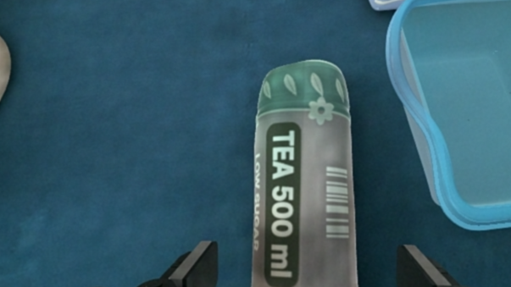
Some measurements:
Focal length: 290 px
distance from fingertips to the surface at (208, 61)	7 in
the surface at (35, 55) L/R of the jaws	left
Own-frame vertical fingertip shift toward the surface at (35, 55)	up
